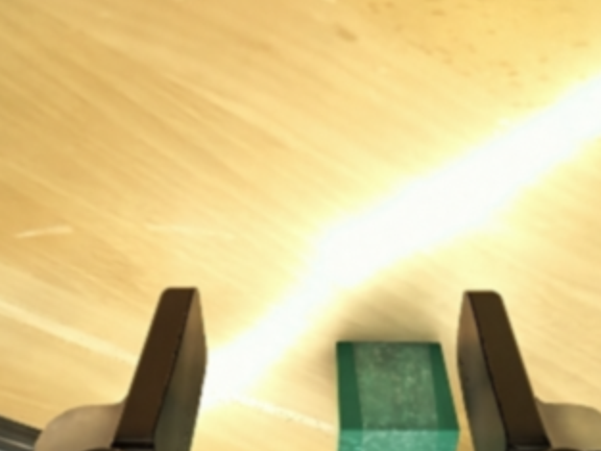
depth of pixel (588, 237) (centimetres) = 20.8
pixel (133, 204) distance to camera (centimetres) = 20.6
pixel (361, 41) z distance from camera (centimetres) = 17.6
